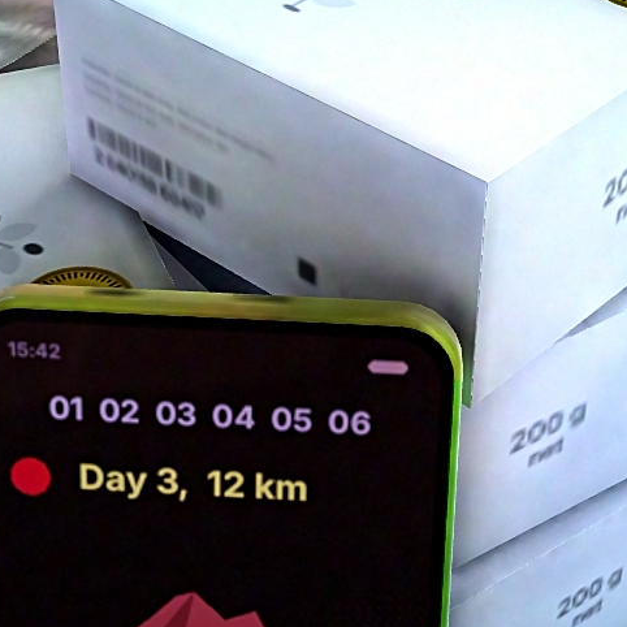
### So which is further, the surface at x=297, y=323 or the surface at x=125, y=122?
The surface at x=125, y=122

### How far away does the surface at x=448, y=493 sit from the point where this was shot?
About 11.6 in

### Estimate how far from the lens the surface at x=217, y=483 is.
About 11.7 in

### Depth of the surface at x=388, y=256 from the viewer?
About 11.8 in

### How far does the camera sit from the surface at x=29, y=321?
About 11.4 in

